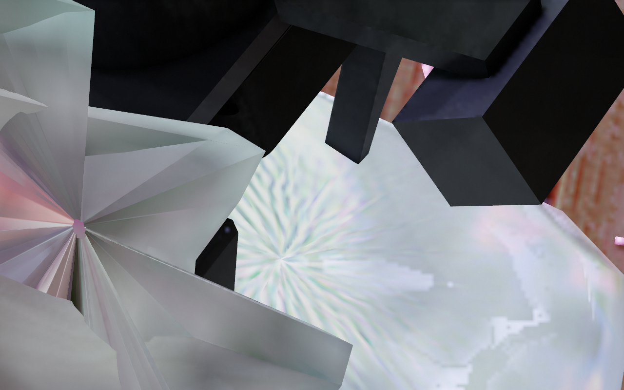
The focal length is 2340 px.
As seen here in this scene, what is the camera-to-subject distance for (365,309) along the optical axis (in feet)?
1.763

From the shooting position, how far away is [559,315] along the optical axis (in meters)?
0.541

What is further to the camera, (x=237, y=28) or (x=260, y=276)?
(x=260, y=276)

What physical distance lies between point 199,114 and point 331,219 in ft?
0.311

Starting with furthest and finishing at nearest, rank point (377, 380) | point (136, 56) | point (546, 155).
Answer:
point (377, 380)
point (136, 56)
point (546, 155)

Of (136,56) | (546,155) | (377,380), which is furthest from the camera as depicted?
(377,380)

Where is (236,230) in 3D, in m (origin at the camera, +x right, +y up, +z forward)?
(-0.015, -0.007, 0.477)

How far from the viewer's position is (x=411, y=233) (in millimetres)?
548

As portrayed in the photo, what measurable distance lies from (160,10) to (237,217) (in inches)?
3.73

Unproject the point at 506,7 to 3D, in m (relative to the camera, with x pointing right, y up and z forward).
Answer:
(0.036, 0.035, 0.437)

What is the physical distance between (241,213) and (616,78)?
4.97 inches

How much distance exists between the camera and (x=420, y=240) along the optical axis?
1.794ft

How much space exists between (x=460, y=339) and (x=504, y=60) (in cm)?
11.7

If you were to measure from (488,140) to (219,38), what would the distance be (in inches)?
2.77

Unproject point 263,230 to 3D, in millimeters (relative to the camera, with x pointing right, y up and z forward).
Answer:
(-11, -8, 543)

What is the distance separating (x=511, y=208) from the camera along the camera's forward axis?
21.85 inches

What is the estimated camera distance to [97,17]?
0.461m

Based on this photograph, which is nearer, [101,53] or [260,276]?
[101,53]

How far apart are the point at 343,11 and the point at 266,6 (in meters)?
0.032

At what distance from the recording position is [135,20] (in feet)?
1.510

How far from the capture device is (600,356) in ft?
1.785

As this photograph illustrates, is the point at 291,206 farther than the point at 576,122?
Yes

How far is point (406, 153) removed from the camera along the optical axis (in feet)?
1.844
